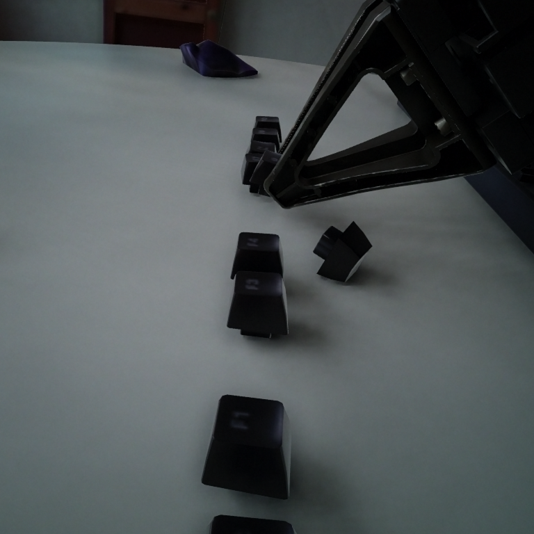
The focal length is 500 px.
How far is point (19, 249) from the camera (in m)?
0.17
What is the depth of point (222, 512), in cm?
9.9
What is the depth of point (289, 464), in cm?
10.1
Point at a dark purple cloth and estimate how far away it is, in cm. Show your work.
Location: (213, 59)
Opposite edges: (181, 45), (244, 76)
Size in the image = √((244 − 181)² + (76 − 45)²) = 70 px
Real size ≈ 6.5 cm
Distance = focal length × real size / size in the image = 500 × 6.5 / 70 = 46.4 cm
